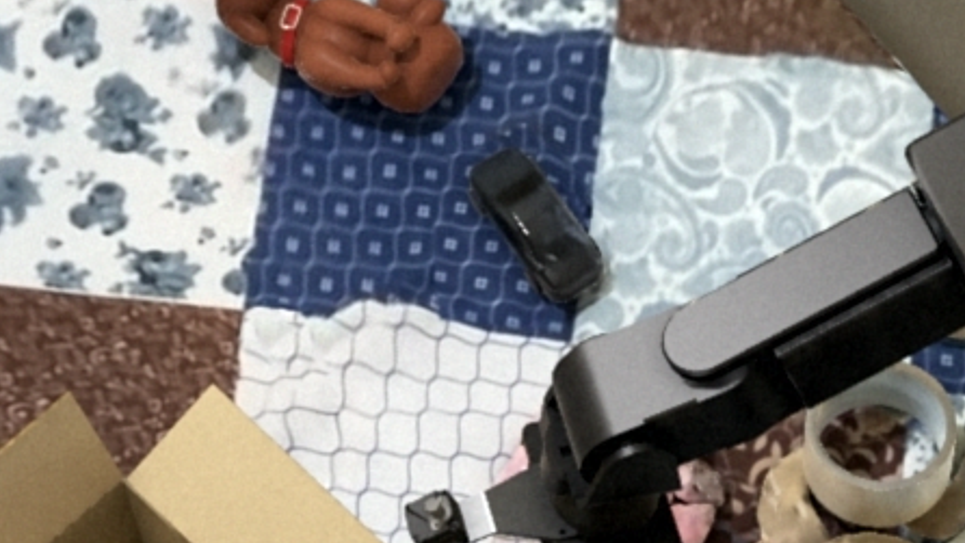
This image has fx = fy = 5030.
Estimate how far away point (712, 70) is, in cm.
304.3
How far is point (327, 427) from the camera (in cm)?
294.0
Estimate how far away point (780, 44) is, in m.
3.052
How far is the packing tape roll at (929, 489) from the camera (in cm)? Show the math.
True span ≈ 9.4 cm
Edge pixels: (852, 522), (938, 384)
Apparent span = sqrt((938 - 852)^2 + (522 - 384)^2) = 163 px
Distance = focal length * true span / apparent span = 5030 * 9.4 / 163 = 290.1 cm
